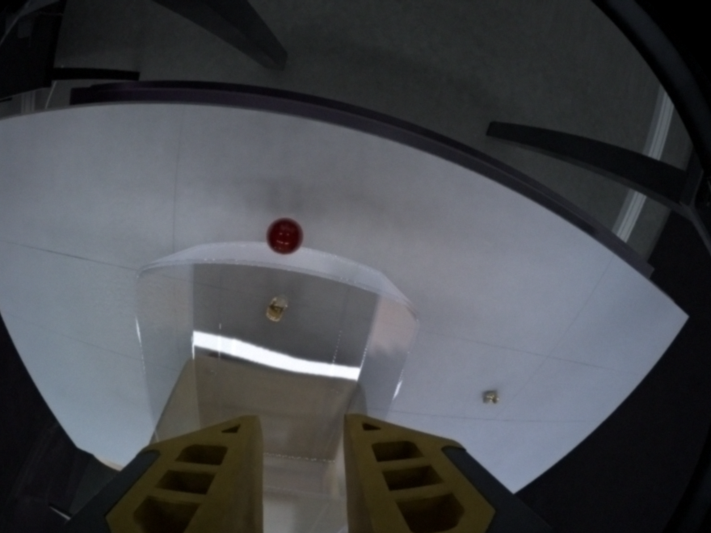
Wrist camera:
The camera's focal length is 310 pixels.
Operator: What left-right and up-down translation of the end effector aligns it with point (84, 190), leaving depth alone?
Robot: 141 millimeters left / 79 millimeters up.
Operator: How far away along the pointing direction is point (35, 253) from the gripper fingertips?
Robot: 114 millimeters.
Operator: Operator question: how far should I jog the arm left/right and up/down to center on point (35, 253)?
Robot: 220 millimeters left / 43 millimeters up.
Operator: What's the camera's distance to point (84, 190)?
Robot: 140 millimeters.
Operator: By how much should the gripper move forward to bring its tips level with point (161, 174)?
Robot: 97 millimeters.
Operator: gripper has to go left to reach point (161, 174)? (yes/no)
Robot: Yes.
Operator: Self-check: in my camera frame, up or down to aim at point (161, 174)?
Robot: Up.
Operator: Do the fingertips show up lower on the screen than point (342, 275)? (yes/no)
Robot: Yes.
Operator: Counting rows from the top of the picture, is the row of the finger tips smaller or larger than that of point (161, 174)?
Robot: Larger.
